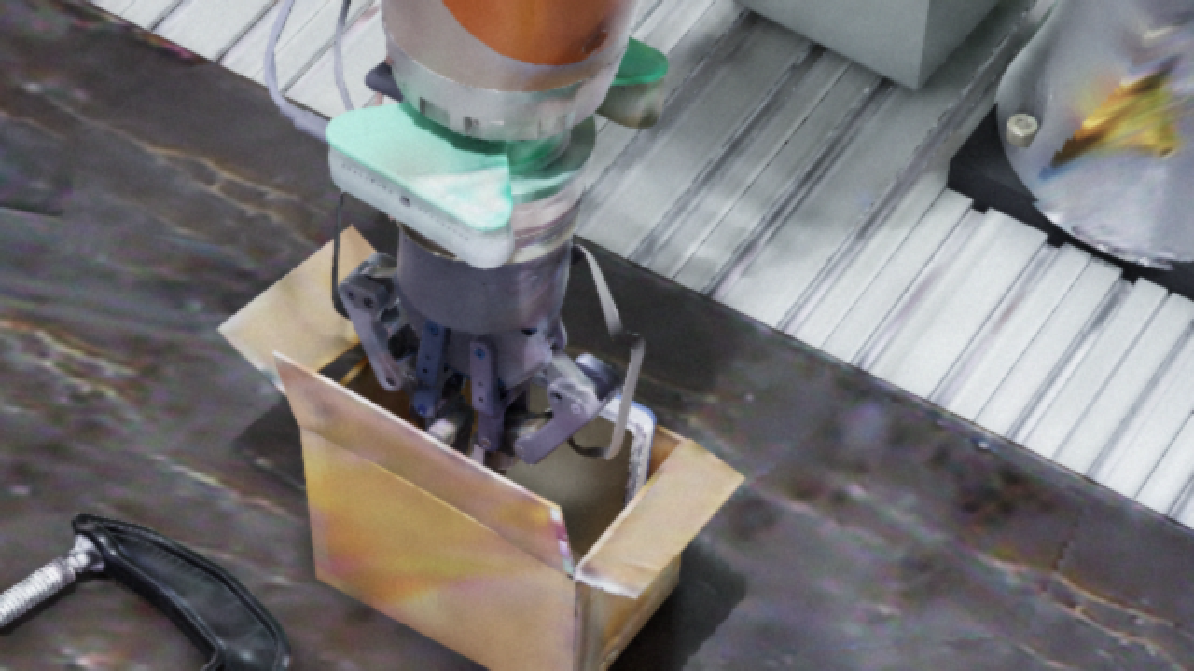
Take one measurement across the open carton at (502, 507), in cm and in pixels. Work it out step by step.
Real size ≈ 22.4 cm
Endpoints: (261, 374), (665, 598)
Apparent size = sqrt((665 - 261)^2 + (598 - 374)^2) = 462 px
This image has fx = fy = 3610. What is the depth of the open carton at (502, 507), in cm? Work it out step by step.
Distance from the camera = focal length * real size / apparent size = 3610 * 22.4 / 462 = 175.0 cm
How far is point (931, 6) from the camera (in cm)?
194.7
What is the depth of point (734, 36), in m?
2.033
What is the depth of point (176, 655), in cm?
172.0
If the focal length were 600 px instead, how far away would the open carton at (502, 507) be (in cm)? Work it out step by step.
Distance from the camera = focal length * real size / apparent size = 600 * 22.4 / 462 = 29.1 cm
